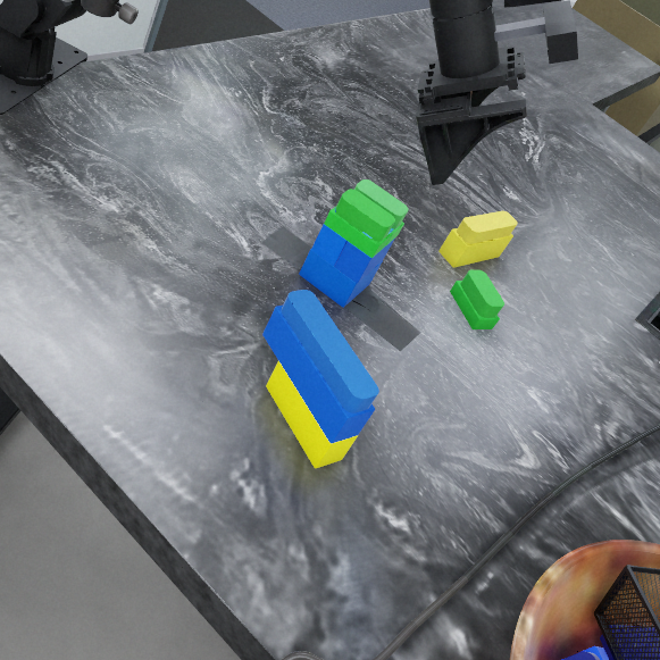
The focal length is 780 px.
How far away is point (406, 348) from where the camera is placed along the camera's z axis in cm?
84.9

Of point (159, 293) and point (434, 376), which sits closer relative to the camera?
point (159, 293)

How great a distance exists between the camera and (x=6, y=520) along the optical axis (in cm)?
157.4

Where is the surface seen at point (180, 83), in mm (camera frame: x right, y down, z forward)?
(-202, -332, 1043)

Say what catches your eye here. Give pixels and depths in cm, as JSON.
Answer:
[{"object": "yellow toy block", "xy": [475, 237], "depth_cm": 96.3}, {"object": "green toy block", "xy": [482, 291], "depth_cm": 90.7}, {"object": "blue stepped toy block", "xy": [324, 375], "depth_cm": 66.3}]

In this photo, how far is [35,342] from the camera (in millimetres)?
674

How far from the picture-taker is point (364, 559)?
2.133 ft

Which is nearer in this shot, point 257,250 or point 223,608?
point 223,608

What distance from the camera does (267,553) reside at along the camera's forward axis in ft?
2.038

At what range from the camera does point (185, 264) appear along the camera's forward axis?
2.656 ft

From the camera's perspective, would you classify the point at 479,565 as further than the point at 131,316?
No

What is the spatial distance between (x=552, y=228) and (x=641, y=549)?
1.988ft

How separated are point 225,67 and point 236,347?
1.768 feet

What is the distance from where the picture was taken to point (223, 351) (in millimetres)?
747

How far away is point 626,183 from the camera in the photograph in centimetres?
137.1

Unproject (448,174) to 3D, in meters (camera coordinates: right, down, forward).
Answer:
(0.118, -0.156, 0.776)

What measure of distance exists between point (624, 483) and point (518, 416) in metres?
0.130

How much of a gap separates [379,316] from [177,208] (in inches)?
10.01
